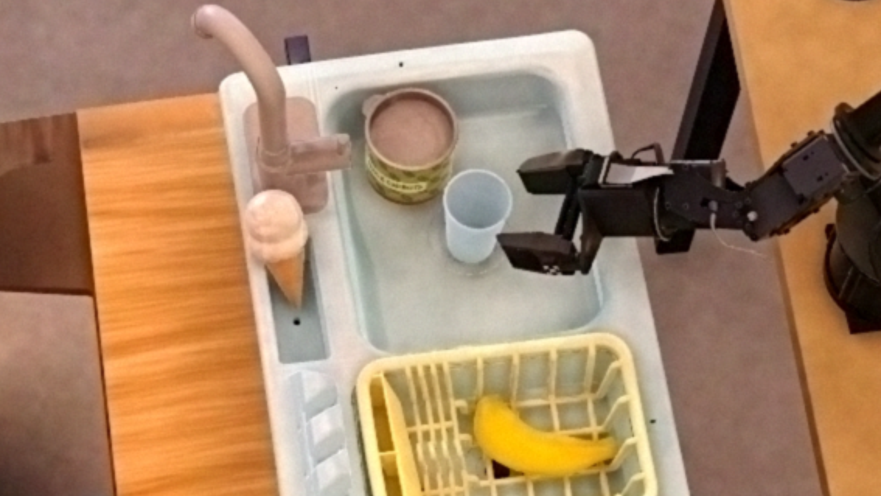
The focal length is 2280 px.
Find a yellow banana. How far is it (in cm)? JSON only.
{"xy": [558, 456], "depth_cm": 152.7}
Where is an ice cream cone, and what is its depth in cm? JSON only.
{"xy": [283, 215], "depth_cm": 152.6}
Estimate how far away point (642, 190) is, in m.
1.469
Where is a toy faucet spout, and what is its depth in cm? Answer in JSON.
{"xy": [263, 81], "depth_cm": 145.1}
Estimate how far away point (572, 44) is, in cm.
163.3
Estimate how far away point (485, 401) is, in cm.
154.8
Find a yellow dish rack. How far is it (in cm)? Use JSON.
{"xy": [393, 485], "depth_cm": 153.5}
